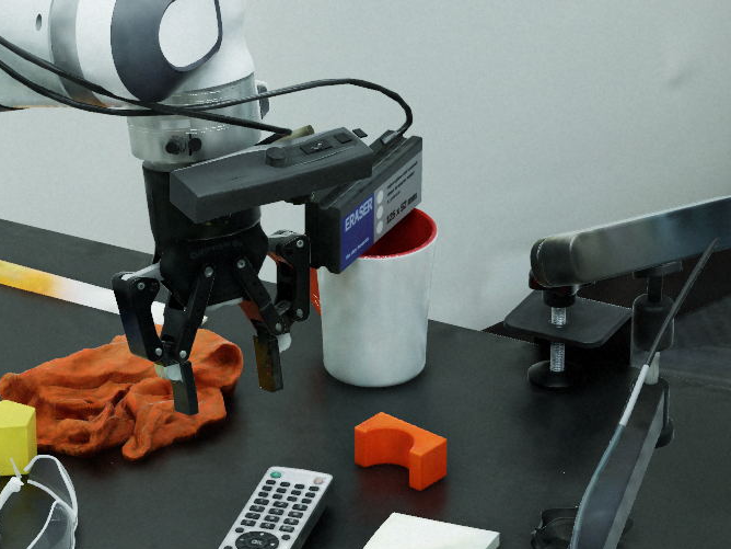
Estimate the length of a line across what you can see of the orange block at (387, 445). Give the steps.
Real span ≈ 6.9 cm
Endpoints: (354, 432), (446, 470)
Apparent span = √((446 - 354)² + (470 - 432)²) = 100 px
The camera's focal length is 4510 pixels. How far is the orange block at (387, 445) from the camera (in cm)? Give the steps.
Distance = focal length × real span / apparent span = 4510 × 6.9 / 100 = 311.2 cm
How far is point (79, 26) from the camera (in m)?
2.86
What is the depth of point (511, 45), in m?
4.67
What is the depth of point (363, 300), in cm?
321.0
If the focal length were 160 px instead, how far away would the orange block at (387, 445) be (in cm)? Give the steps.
Distance = focal length × real span / apparent span = 160 × 6.9 / 100 = 11.0 cm
